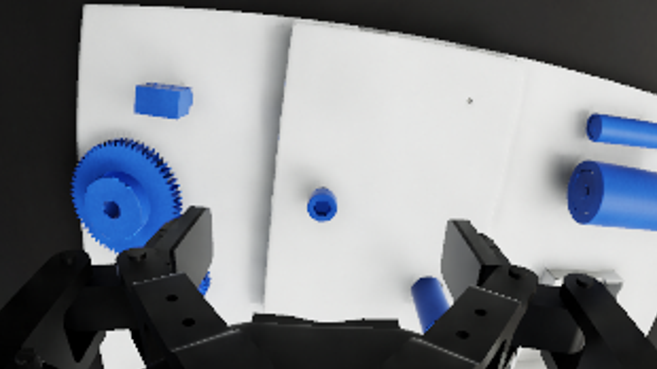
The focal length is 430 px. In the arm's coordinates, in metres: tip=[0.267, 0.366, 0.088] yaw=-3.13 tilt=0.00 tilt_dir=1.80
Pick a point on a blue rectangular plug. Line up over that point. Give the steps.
Blue rectangular plug: at (166, 104)
Going straight down, the gripper lands at: (329, 202)
Error right in the image ≈ -0.071 m
Error up in the image ≈ 0.040 m
Image right, in the arm's axes = (cos(yaw), sin(yaw)) = (cos(-3.13), sin(-3.13)) = (-1.000, -0.012)
Image up, in the arm's axes = (-sin(yaw), cos(yaw)) = (0.012, -1.000)
Move = error right · image right + error up · image up = -0.071 · (-1.000, -0.012) + 0.040 · (0.012, -1.000) = (0.071, -0.039) m
New position = tip + move = (0.267, 0.366) + (0.071, -0.039) = (0.338, 0.327) m
Distance to move = √(0.071² + (-0.039)²) = 0.081 m
Lined up before moving (within 0.02 m)? 0.081 ≥ 0.02, so no
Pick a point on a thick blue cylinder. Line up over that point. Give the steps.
Thick blue cylinder: at (628, 194)
Going straight down, the gripper lands at: (329, 202)
Error right in the image ≈ 0.145 m
Error up in the image ≈ 0.010 m
Image right, in the arm's axes = (cos(yaw), sin(yaw)) = (cos(-3.13), sin(-3.13)) = (-1.000, -0.012)
Image up, in the arm's axes = (-sin(yaw), cos(yaw)) = (0.012, -1.000)
Move = error right · image right + error up · image up = 0.145 · (-1.000, -0.012) + 0.010 · (0.012, -1.000) = (-0.145, -0.012) m
New position = tip + move = (0.267, 0.366) + (-0.145, -0.012) = (0.122, 0.354) m
Distance to move = √((-0.145)² + (-0.012)²) = 0.145 m
Lined up before moving (within 0.02 m)? 0.145 ≥ 0.02, so no
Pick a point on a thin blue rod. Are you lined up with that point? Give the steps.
Thin blue rod: at (613, 130)
Going straight down, the gripper lands at: (329, 202)
Error right in the image ≈ 0.141 m
Error up in the image ≈ 0.038 m
Image right, in the arm's axes = (cos(yaw), sin(yaw)) = (cos(-3.13), sin(-3.13)) = (-1.000, -0.012)
Image up, in the arm's axes = (-sin(yaw), cos(yaw)) = (0.012, -1.000)
Move = error right · image right + error up · image up = 0.141 · (-1.000, -0.012) + 0.038 · (0.012, -1.000) = (-0.141, -0.040) m
New position = tip + move = (0.267, 0.366) + (-0.141, -0.040) = (0.126, 0.326) m
Distance to move = √((-0.141)² + (-0.040)²) = 0.147 m
Lined up (within 0.02 m)? 0.147 ≥ 0.02, so no
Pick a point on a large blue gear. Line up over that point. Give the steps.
Large blue gear: at (128, 179)
Going straight down, the gripper lands at: (329, 202)
Error right in the image ≈ -0.097 m
Error up in the image ≈ 0.002 m
Image right, in the arm's axes = (cos(yaw), sin(yaw)) = (cos(-3.13), sin(-3.13)) = (-1.000, -0.012)
Image up, in the arm's axes = (-sin(yaw), cos(yaw)) = (0.012, -1.000)
Move = error right · image right + error up · image up = -0.097 · (-1.000, -0.012) + 0.002 · (0.012, -1.000) = (0.097, -0.001) m
New position = tip + move = (0.267, 0.366) + (0.097, -0.001) = (0.364, 0.365) m
Distance to move = √(0.097² + (-0.001)²) = 0.097 m
Lined up before moving (within 0.02 m)? 0.097 ≥ 0.02, so no
